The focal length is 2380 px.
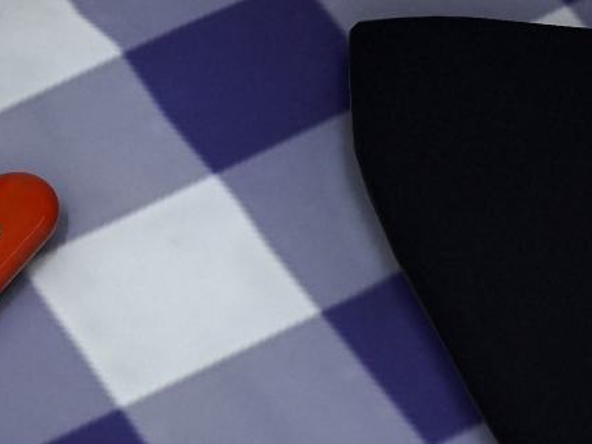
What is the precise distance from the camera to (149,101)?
504 mm

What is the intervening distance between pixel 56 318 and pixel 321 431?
0.059m

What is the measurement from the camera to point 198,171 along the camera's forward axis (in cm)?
49.1

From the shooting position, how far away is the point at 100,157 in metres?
0.495

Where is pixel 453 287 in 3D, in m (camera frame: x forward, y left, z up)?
(0.453, -0.030, -0.012)

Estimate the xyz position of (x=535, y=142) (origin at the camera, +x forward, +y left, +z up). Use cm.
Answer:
(47.2, -4.7, 1.6)

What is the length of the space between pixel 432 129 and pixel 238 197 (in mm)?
43

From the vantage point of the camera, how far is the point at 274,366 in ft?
1.511

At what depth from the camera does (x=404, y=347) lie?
46.1cm

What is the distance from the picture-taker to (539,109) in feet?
1.567

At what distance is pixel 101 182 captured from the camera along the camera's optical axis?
491 millimetres

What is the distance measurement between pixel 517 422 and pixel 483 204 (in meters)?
0.049

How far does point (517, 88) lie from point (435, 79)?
17 millimetres

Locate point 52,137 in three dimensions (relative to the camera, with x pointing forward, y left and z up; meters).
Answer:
(0.499, 0.051, 0.018)

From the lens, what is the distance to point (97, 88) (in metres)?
0.507

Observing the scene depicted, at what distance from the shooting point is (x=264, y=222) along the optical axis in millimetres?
482

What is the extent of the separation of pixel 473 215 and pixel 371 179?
0.079 feet

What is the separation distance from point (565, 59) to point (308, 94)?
5.5 centimetres
